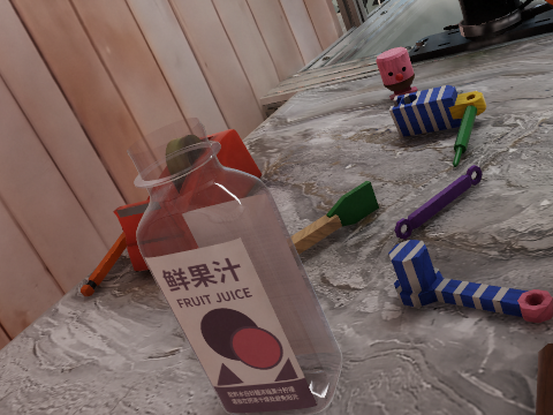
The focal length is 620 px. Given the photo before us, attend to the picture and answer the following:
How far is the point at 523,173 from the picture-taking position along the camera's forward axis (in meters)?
0.421

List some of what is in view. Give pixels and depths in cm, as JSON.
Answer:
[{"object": "link", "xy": [417, 221], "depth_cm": 40.5}, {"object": "clear plastic bottle", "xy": [229, 272], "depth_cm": 26.2}, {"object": "wooden stick", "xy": [336, 216], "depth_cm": 43.5}]

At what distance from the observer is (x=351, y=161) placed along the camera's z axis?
55.5 cm

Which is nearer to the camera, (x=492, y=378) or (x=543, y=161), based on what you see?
(x=492, y=378)

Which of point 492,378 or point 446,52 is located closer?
point 492,378

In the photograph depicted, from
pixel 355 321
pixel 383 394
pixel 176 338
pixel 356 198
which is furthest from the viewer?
pixel 356 198

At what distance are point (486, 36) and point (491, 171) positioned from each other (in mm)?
305

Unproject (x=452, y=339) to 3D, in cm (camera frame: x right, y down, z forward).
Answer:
(8.6, 6.5, 30.6)

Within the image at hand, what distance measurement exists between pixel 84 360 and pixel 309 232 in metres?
0.179

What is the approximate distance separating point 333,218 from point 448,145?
0.136 metres

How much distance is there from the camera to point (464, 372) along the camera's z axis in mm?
284

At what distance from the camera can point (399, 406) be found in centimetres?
28.1

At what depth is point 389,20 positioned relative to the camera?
3.304ft

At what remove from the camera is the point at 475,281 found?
0.339 metres

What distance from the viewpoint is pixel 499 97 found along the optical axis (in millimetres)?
553

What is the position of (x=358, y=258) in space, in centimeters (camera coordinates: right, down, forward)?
(5.4, 3.4, 40.6)

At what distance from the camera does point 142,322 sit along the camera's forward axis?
44.4 centimetres

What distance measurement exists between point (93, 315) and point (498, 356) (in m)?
0.316
